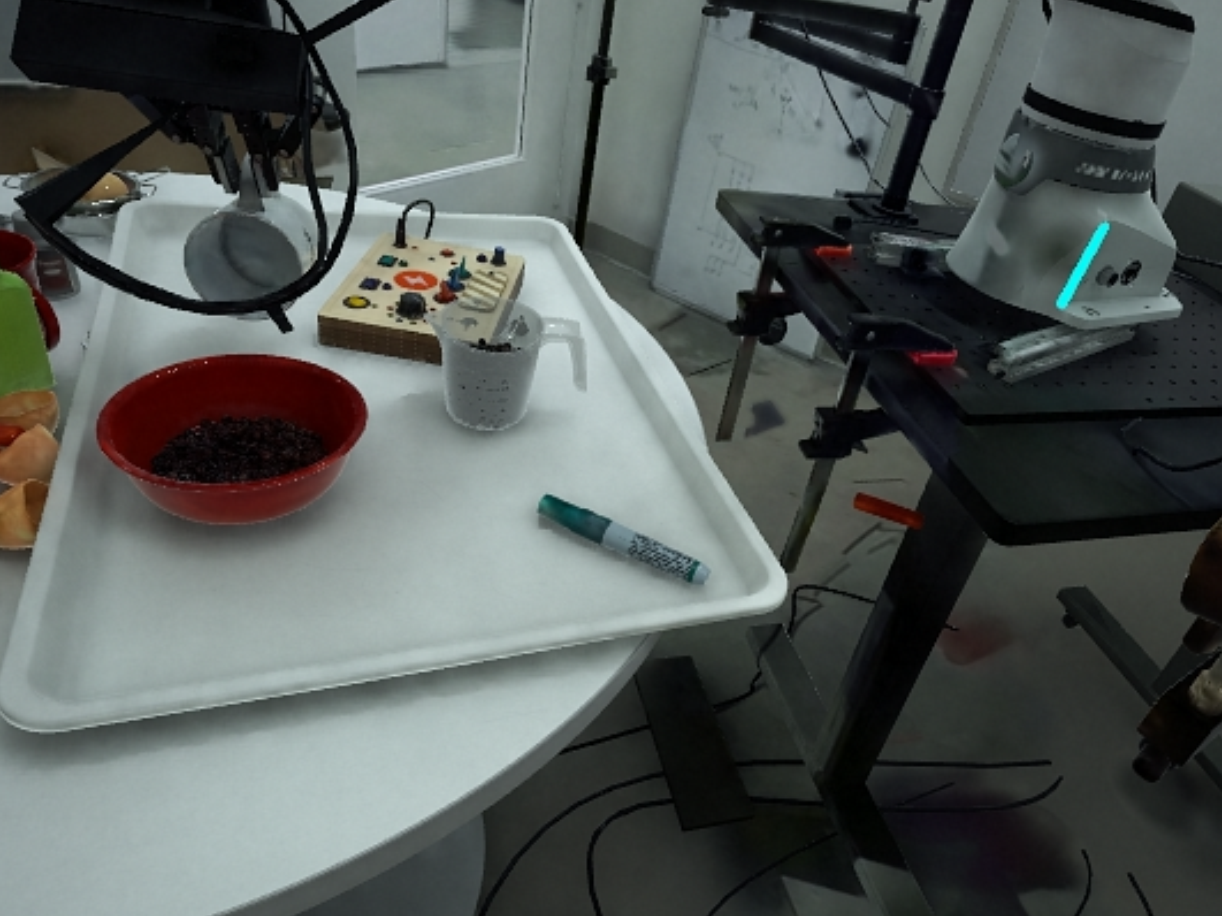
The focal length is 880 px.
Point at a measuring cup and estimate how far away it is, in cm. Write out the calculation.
Location: (468, 383)
Edges: (496, 297), (524, 412)
Size in the image = sqrt((524 - 496)^2 + (412 - 297)^2) = 118 px
Real size ≈ 10.0 cm
Depth = focal length * real size / size in the image = 880 * 10.0 / 118 = 74.6 cm
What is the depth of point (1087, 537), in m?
0.608
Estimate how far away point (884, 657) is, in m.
1.134
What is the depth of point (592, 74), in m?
1.319
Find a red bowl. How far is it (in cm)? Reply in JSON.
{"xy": [314, 390], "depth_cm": 66.2}
